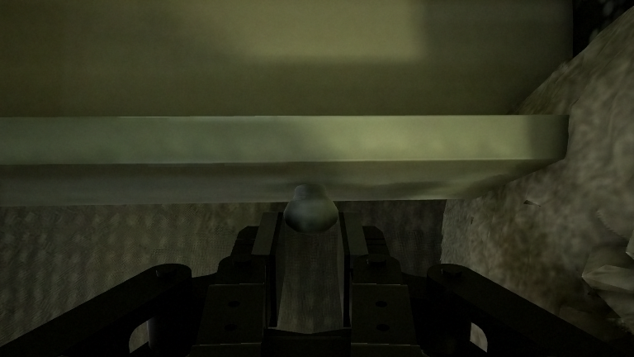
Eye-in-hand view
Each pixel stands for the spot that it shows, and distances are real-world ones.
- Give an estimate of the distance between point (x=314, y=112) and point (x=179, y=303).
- 0.110 m
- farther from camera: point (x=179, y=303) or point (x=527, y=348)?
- Point (x=179, y=303)
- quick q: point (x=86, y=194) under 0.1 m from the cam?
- No
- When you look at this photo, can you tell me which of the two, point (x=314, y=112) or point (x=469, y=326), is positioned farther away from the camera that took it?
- Point (x=314, y=112)
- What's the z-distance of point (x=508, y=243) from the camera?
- 0.190 m
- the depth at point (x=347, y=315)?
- 0.162 m
